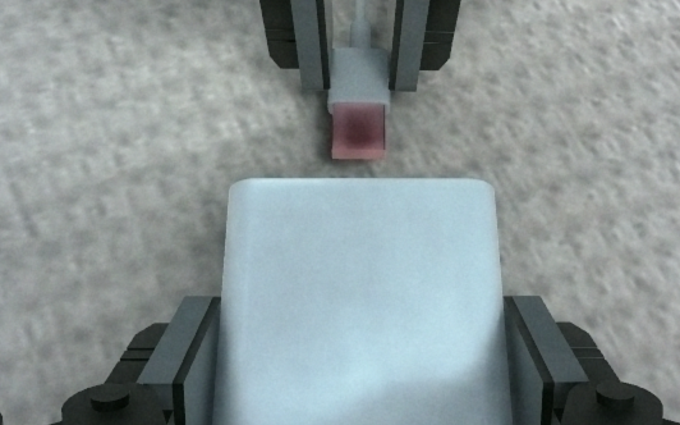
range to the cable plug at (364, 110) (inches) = 8
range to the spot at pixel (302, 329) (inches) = 6
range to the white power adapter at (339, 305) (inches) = 6
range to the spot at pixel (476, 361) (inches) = 6
